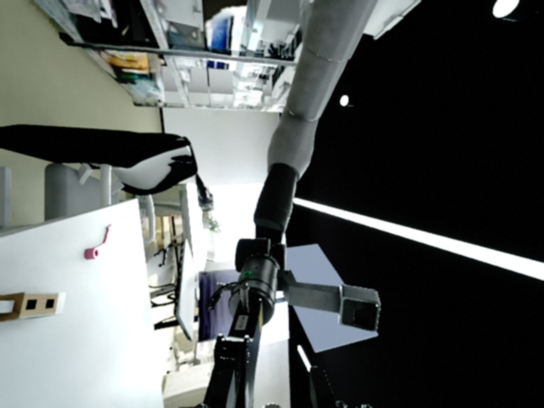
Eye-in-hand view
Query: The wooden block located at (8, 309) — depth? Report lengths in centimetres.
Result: 23.5 centimeters
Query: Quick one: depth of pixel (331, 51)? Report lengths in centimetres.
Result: 33.9 centimeters
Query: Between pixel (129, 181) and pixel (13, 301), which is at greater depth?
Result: pixel (129, 181)
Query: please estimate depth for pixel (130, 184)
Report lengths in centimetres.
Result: 115.3 centimeters
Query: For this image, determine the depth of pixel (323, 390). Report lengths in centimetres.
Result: 10.1 centimeters
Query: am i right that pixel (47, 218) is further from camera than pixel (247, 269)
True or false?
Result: true
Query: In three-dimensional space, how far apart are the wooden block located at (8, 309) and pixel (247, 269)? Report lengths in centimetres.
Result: 26.3 centimeters
